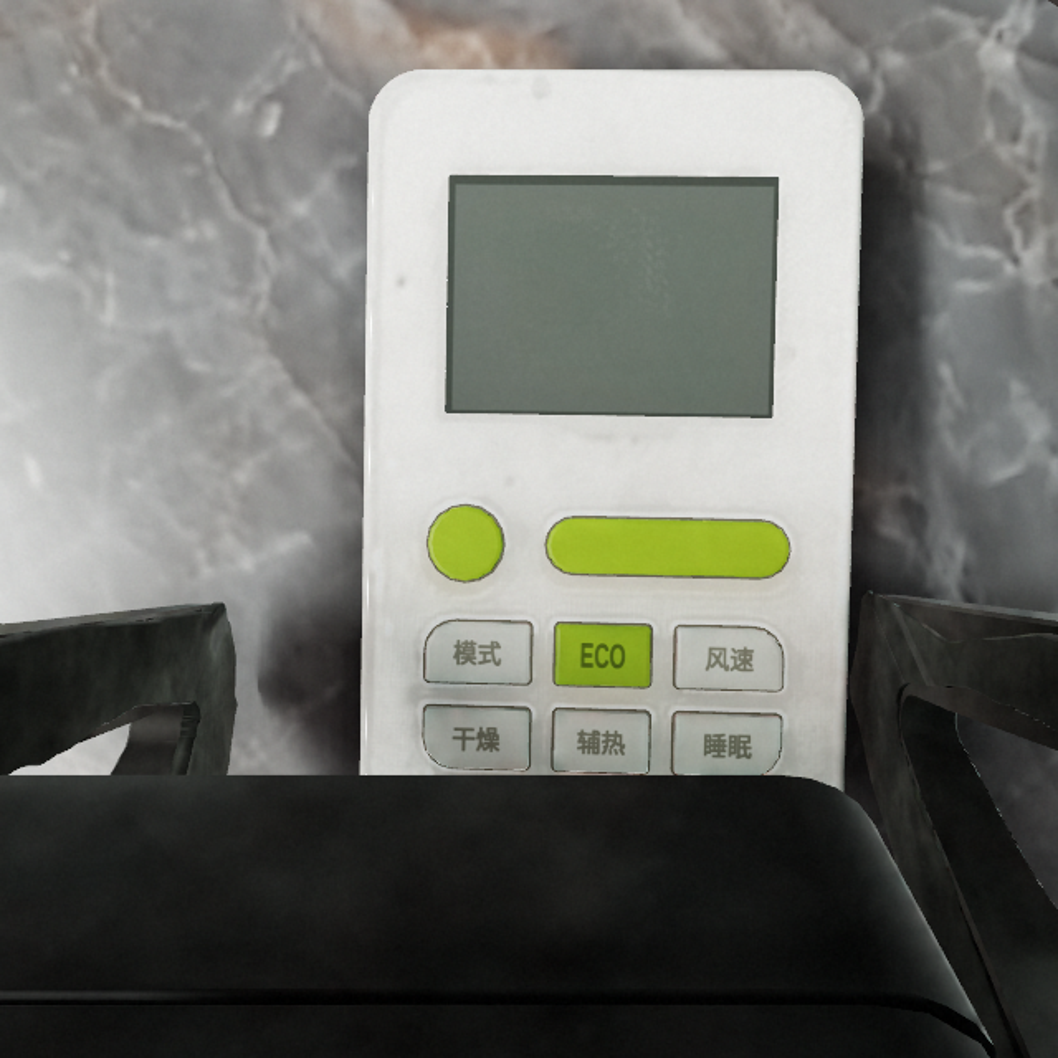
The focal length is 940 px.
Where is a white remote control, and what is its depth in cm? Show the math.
Position in the image: (675, 306)
Edges: (365, 422), (854, 431)
Size in pixels = √((854 − 365)² + (431 − 422)²) = 489 px
Actual size ≈ 5.4 cm
Distance = focal length × actual size / size in pixels = 940 × 5.4 / 489 = 10.4 cm
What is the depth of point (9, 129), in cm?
12.5
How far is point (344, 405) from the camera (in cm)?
12.4
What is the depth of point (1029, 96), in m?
0.12
